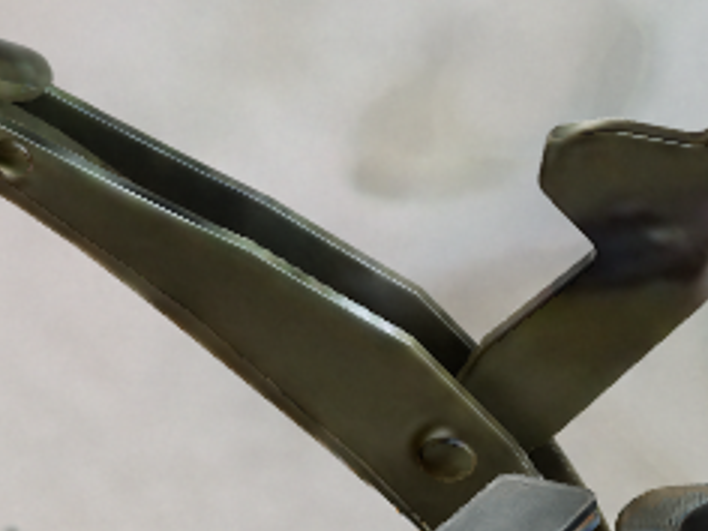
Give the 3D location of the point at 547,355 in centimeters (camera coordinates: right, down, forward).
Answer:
(2.0, 1.0, 15.1)

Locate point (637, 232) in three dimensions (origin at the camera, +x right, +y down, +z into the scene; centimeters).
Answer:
(2.8, -0.3, 14.1)

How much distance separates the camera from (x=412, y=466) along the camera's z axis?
0.16 m

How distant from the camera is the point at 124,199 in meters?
0.14

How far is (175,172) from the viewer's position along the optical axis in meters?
0.15

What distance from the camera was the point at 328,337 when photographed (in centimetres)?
14.9

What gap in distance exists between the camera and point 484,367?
154mm

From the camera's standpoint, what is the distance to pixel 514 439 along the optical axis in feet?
0.51

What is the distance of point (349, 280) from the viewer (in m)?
0.16

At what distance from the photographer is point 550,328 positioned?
149 mm

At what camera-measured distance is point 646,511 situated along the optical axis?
13.4cm

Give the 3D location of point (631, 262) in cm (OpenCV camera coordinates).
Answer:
(2.8, 0.0, 14.3)
